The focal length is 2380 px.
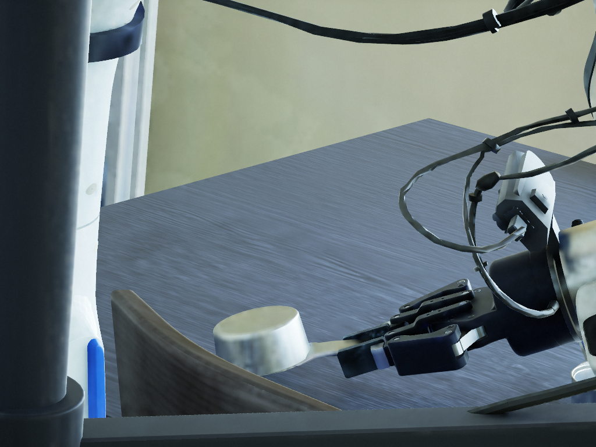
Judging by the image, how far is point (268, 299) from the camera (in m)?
1.976

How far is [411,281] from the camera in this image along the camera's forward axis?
80.95 inches

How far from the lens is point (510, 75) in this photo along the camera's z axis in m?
3.110

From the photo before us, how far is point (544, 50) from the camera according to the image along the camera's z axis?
307.2 cm

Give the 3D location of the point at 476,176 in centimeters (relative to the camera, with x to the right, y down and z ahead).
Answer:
(17.9, -4.8, 239.5)

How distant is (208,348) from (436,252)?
356 mm

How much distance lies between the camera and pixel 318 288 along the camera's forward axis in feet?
6.614

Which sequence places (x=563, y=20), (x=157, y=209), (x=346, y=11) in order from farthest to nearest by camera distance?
1. (x=346, y=11)
2. (x=563, y=20)
3. (x=157, y=209)

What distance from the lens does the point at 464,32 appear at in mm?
1285

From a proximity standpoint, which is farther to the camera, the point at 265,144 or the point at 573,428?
the point at 265,144

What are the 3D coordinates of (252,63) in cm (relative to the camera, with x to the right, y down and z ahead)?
(-6.4, -22.6, 336.0)

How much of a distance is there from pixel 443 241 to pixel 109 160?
1.889m

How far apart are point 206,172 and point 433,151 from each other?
1016mm

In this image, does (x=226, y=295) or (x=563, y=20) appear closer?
(x=226, y=295)

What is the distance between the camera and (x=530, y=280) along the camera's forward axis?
172.8 centimetres

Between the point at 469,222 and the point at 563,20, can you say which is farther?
the point at 563,20

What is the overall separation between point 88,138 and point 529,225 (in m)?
0.539

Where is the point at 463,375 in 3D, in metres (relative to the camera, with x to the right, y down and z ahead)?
(0.129, 0.118, 1.852)

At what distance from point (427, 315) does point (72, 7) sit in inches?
42.94

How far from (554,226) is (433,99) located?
4.777ft

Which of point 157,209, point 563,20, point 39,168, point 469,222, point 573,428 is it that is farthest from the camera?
point 563,20

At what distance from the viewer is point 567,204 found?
91.81 inches

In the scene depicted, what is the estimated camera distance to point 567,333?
68.26 inches
